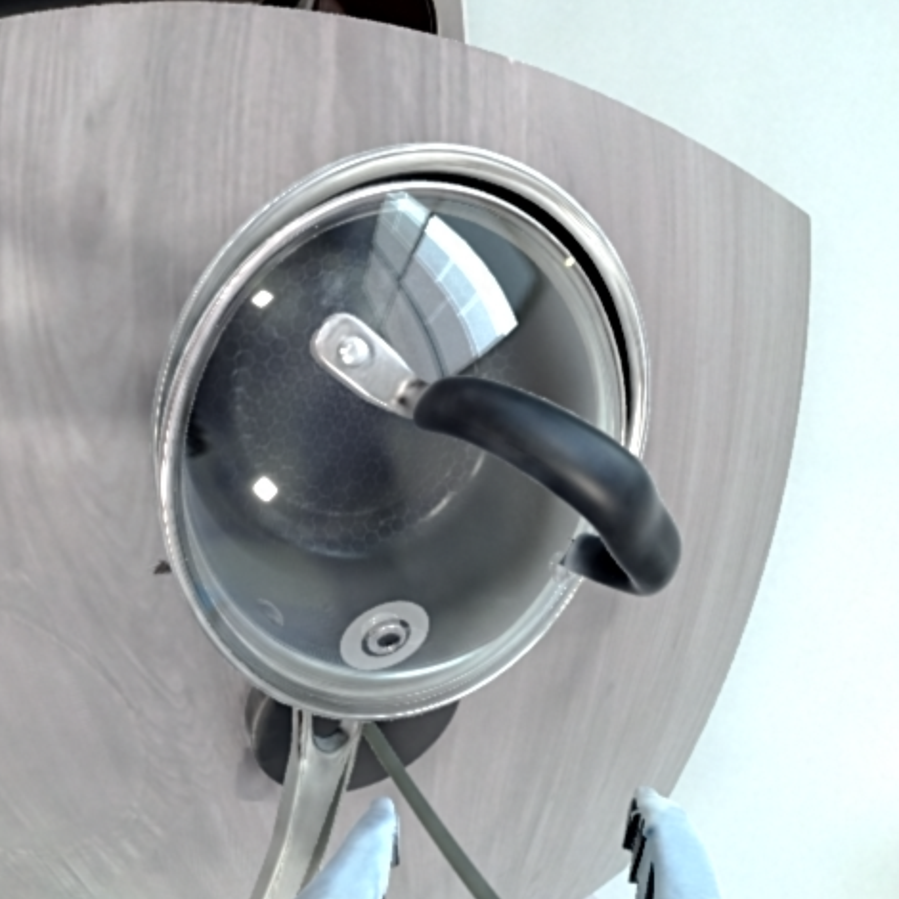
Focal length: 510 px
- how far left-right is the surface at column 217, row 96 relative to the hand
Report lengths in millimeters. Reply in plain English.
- Compared with the fingertips, the surface at column 217, row 96 sits off to the side by 79 mm to the left.
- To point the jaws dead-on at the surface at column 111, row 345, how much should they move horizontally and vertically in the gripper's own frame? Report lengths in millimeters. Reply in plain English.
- The alignment correction needed for the surface at column 111, row 345 in the tool frame is 113 mm to the left and 113 mm up.
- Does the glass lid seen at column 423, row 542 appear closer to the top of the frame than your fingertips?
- Yes.
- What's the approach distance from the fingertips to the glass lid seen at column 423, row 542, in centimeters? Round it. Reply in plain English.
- The axial distance from the jaws to the glass lid seen at column 423, row 542 is 2 cm.
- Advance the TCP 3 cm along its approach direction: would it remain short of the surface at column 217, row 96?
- yes
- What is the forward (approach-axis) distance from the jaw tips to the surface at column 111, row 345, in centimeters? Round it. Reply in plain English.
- The axial distance from the jaws to the surface at column 111, row 345 is 7 cm.
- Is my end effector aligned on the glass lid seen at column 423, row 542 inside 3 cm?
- no
